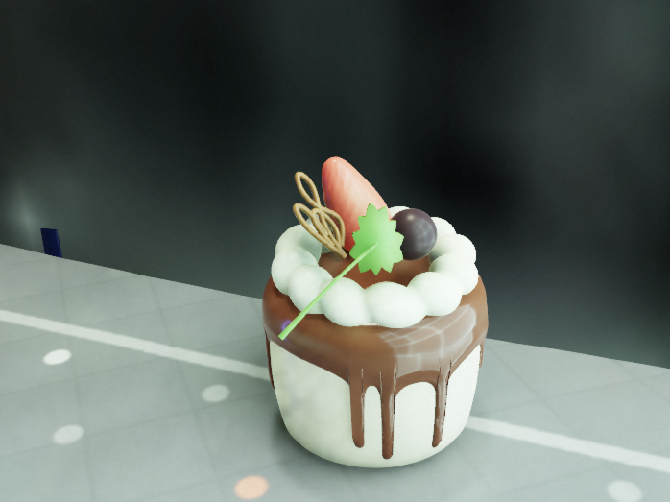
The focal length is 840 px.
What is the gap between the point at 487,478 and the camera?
0.233m

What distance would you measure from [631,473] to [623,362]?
57 mm

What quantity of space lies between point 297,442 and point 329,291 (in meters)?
0.058

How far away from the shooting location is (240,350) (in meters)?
0.292

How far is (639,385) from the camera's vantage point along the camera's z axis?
269 millimetres

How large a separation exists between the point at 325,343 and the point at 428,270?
0.135 feet

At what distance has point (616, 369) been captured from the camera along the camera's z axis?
278mm

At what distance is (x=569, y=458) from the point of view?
23.9 centimetres

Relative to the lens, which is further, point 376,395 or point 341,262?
point 341,262

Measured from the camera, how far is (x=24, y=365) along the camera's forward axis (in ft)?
0.953

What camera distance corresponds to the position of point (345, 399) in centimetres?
22.3

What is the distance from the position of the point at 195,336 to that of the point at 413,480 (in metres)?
0.105

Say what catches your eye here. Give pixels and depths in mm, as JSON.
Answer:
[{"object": "cream cake", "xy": [361, 280], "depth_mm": 235}]

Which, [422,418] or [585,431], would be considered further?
[585,431]

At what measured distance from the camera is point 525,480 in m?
0.231

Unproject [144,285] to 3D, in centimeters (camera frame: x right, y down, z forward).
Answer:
(-7.8, 1.4, 34.0)

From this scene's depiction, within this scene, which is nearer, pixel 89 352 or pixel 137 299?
pixel 89 352

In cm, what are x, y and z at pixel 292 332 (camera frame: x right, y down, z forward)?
(-1.1, 2.2, 22.3)
